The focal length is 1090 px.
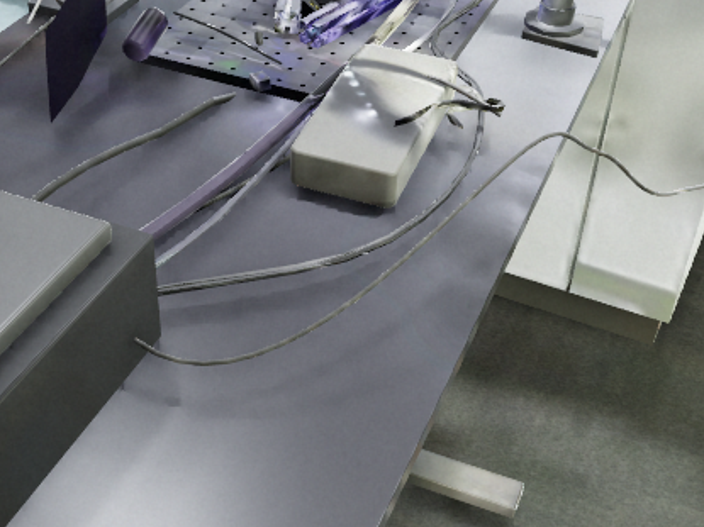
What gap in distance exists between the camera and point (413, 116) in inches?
38.07

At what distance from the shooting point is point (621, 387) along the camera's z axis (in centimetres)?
217.1

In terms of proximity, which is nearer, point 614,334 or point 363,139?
point 363,139

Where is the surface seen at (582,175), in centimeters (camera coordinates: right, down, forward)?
(43.2, -16.5, 206.0)

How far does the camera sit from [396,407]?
753 mm

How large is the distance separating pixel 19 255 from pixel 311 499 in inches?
9.47

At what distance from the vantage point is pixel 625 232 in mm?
2090

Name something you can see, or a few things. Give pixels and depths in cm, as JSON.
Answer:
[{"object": "power supply brick", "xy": [392, 85], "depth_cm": 100.8}, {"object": "grey-green cord", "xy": [141, 141], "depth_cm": 96.7}]

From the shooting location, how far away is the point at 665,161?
77.58 inches

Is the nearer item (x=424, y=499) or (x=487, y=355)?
(x=424, y=499)

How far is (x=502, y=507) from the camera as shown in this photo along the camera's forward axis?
183.0 cm

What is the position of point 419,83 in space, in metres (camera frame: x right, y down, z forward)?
(0.063, -0.166, 1.012)

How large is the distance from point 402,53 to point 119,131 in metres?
0.28

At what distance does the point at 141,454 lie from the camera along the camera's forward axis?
707 millimetres

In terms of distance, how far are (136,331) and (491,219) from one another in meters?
0.34

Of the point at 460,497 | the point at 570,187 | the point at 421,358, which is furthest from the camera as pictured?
the point at 570,187

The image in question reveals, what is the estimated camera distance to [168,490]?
2.246 ft

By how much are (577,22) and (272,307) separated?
0.57 meters
